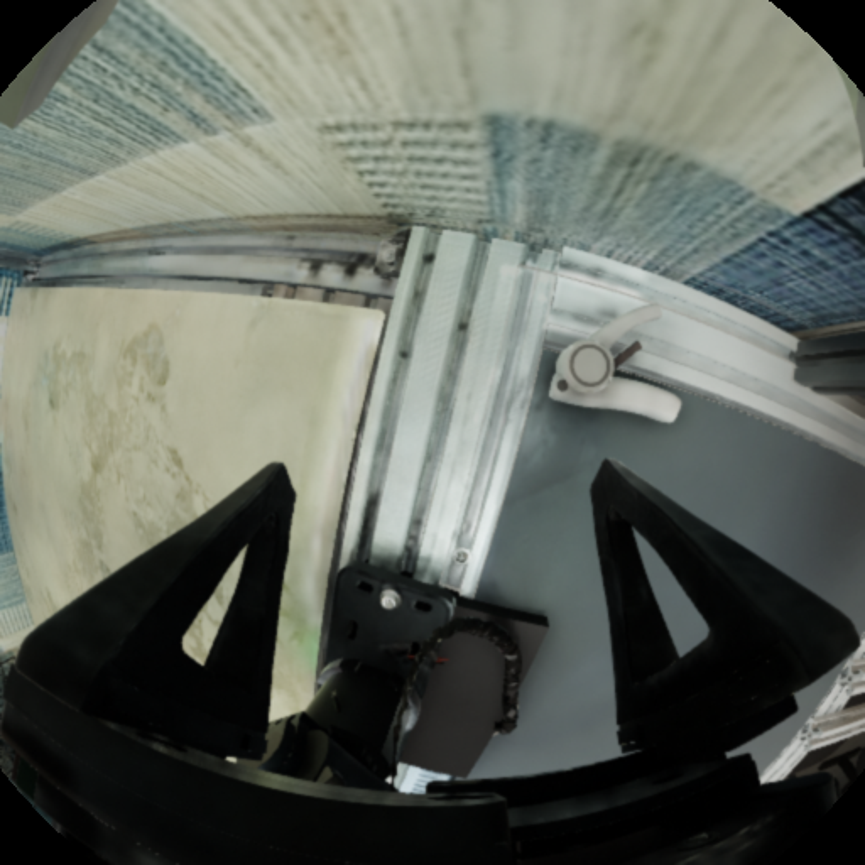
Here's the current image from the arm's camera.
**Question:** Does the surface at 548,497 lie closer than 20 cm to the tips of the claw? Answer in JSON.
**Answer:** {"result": true}

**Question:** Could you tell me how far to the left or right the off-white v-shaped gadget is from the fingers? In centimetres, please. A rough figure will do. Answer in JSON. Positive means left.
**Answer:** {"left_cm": -7}

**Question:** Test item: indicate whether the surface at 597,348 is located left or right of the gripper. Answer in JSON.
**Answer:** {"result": "right"}

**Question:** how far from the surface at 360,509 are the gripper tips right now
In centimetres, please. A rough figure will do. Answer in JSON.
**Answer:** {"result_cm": 14}

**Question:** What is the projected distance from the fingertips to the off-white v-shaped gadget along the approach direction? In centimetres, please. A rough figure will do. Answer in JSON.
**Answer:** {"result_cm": 8}

